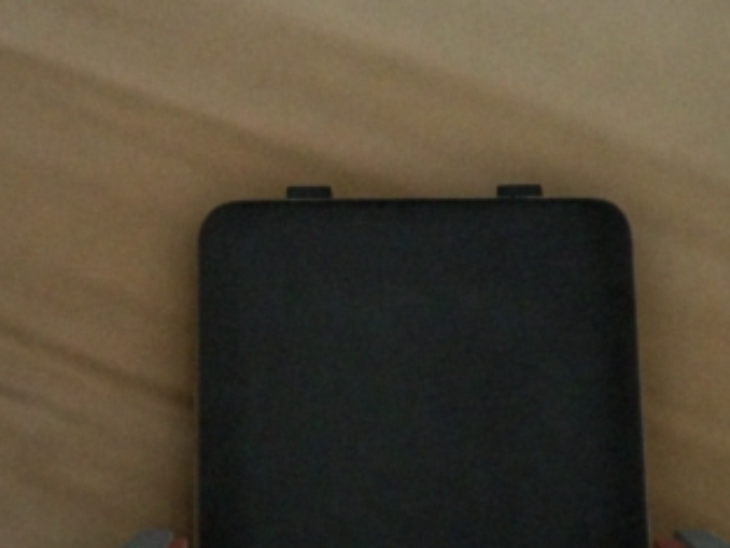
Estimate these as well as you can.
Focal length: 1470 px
Work out how far the surface at 404,257 is from the camera's viewpoint. Roughly is fine.
Answer: 22 centimeters
Estimate depth: the surface at 159,367. Roughly is fine.
Answer: 23 centimeters
For this image, determine the depth of the surface at 52,472. Roughly is fine.
Answer: 23 centimeters
The surface at 404,257 to the surface at 68,10, how far? Roughly is fine.
Answer: 6 centimeters
The surface at 521,15 closer than 10 centimeters to the lens?
Answer: No
What is the distance between the camera and the surface at 64,85? Roughly is fine.
Answer: 22 centimeters
How long would a straight line from the surface at 159,367 to the surface at 521,15 be? Roughly is fine.
Answer: 8 centimeters
